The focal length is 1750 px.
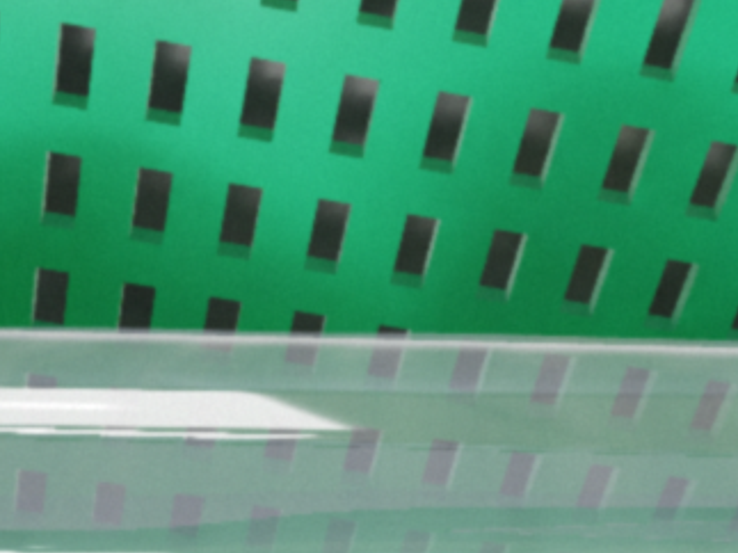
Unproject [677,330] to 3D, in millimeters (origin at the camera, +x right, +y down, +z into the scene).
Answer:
(25, 4, 145)

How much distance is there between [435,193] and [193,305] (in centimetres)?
2.3

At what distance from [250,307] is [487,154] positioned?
2.4cm

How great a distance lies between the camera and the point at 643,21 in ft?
0.416

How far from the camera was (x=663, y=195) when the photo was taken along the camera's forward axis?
13.6cm

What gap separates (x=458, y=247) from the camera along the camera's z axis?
140 millimetres

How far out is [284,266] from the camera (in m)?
0.141

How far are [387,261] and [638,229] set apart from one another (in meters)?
0.020

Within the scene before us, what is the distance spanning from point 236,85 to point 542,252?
28 millimetres

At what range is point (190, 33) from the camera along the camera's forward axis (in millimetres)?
127

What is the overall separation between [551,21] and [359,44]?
0.046ft

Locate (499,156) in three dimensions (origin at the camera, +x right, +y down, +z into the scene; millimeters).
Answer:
(10, -9, 134)

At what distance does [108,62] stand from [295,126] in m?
0.015

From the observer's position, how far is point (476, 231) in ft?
0.455

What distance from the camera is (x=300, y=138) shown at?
13.3cm

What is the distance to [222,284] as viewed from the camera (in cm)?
14.2

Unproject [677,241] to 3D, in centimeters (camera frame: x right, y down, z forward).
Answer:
(2.4, -0.3, 13.9)

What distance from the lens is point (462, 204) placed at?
13.7 centimetres
